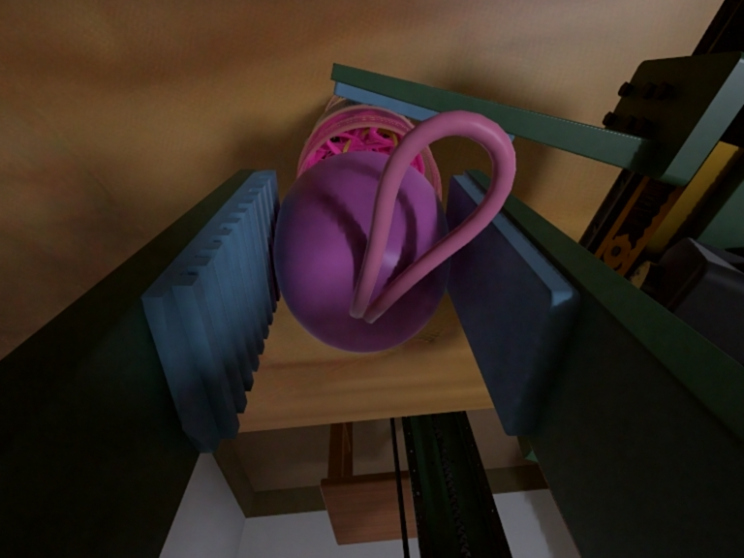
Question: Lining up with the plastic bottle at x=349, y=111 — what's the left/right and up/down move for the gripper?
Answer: The move is 2 mm to the left and 21 mm up.

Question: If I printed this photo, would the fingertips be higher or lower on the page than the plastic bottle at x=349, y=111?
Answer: In the photo, the fingertips appear lower than the plastic bottle at x=349, y=111.

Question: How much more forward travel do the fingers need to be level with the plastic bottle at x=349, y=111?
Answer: Around 16 mm forward.

